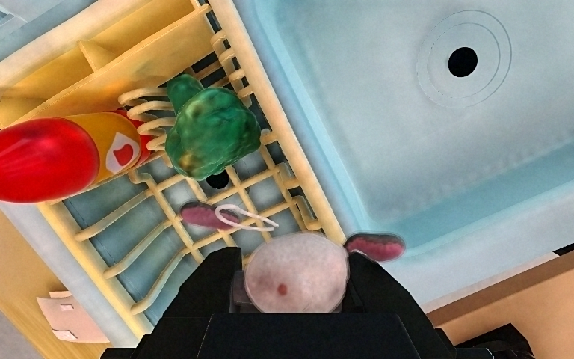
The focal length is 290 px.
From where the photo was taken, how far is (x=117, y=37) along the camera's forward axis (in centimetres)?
14.2

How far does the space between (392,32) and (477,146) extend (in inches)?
3.72

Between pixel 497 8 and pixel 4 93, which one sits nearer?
pixel 4 93

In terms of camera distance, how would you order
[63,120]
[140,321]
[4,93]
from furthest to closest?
[140,321] → [4,93] → [63,120]

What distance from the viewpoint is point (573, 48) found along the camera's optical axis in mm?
181

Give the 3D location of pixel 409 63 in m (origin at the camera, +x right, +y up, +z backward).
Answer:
(0.077, 0.073, -0.185)

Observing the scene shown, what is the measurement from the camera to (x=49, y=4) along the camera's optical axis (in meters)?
0.127

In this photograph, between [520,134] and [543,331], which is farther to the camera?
[543,331]

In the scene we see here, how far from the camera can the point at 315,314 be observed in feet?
0.137

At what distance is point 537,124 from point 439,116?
0.065 metres

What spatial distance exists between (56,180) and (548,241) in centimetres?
23.1

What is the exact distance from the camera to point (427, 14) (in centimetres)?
17.7

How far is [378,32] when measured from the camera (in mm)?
180

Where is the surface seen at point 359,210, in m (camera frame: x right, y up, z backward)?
(0.045, -0.019, -0.181)

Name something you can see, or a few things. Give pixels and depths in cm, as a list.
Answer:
- yellow dish rack (153,51): 13.5 cm
- green broccoli toy (203,134): 12.9 cm
- gray plush mouse (311,261): 8.6 cm

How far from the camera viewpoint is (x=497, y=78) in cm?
18.7

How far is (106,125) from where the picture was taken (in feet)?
0.458

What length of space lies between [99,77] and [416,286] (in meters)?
0.191
